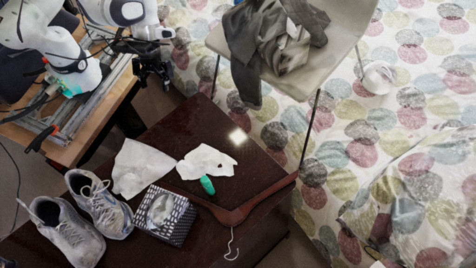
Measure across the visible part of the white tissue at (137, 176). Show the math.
Actual size ≈ 18.6 cm
Edges: (126, 199), (152, 147)
Size in the image = √((152 − 126)² + (199 − 147)²) = 58 px
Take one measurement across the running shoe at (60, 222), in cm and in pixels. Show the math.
Actual size ≈ 25.7 cm
Edges: (35, 197), (98, 260)
Size in the image = √((98 − 35)² + (260 − 197)²) = 89 px
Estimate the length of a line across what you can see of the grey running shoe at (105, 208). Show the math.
Actual size ≈ 24.9 cm
Edges: (76, 168), (126, 236)
Size in the image = √((126 − 76)² + (236 − 168)²) = 84 px
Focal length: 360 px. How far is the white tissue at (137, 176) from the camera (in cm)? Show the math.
Depth = focal length × actual size ÷ size in the image = 360 × 18.6 ÷ 58 = 115.4 cm
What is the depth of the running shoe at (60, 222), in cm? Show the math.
Depth = focal length × actual size ÷ size in the image = 360 × 25.7 ÷ 89 = 104.0 cm
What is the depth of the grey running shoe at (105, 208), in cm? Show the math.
Depth = focal length × actual size ÷ size in the image = 360 × 24.9 ÷ 84 = 106.7 cm
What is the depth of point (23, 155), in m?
2.127
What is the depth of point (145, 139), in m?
1.196
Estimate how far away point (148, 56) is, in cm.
112.0
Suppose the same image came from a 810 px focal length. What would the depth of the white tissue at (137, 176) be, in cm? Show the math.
Depth = focal length × actual size ÷ size in the image = 810 × 18.6 ÷ 58 = 259.8 cm
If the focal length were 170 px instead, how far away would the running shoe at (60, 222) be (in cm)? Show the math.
Depth = focal length × actual size ÷ size in the image = 170 × 25.7 ÷ 89 = 49.1 cm
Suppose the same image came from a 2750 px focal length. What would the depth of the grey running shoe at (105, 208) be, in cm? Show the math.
Depth = focal length × actual size ÷ size in the image = 2750 × 24.9 ÷ 84 = 815.2 cm
